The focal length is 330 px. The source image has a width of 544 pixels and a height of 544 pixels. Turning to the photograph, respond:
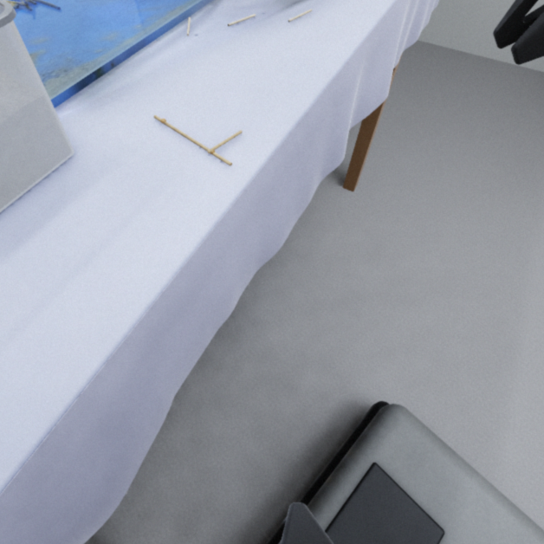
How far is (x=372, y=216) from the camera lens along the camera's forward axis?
1.20 meters

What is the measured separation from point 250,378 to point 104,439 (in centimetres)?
70.9

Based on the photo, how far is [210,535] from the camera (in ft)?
2.40

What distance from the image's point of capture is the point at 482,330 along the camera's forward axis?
3.249 feet

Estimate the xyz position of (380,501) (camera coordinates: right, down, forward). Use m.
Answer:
(0.194, 0.412, 0.602)

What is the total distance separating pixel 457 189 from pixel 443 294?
1.605 feet

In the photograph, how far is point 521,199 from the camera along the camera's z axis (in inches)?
49.51

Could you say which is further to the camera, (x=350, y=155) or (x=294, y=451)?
(x=350, y=155)

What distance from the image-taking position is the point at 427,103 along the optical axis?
1.55 metres

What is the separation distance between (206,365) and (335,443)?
1.279 ft

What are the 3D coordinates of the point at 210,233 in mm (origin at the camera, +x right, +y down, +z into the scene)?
(-45, -28, 232)

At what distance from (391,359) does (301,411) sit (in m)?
0.29

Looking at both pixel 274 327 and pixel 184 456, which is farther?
pixel 274 327

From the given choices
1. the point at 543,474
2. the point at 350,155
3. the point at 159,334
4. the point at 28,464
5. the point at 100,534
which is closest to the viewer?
the point at 28,464

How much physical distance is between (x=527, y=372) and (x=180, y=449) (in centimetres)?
95.6

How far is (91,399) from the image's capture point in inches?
7.34

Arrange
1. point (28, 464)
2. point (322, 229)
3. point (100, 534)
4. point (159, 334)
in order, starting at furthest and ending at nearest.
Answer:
point (322, 229) > point (100, 534) > point (159, 334) > point (28, 464)

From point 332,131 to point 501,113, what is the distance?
5.220 ft

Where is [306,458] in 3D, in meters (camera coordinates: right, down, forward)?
(0.082, 0.453, 0.811)

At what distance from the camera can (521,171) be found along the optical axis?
1333 millimetres

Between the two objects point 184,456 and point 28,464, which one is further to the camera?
point 184,456

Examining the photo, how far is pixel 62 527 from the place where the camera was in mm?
213

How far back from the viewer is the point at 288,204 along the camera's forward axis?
0.37m
